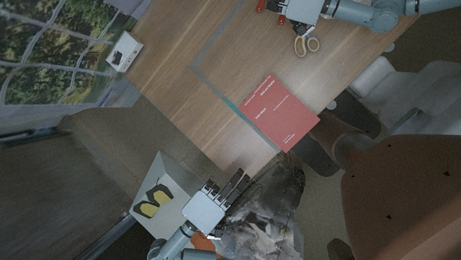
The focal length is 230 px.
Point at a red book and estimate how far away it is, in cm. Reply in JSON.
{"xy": [292, 121], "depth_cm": 80.1}
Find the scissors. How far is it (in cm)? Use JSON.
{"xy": [310, 37], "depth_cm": 76.4}
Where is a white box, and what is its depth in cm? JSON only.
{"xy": [124, 43], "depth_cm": 85.7}
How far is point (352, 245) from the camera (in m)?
0.393
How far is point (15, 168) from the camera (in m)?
1.506
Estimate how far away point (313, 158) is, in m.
1.432
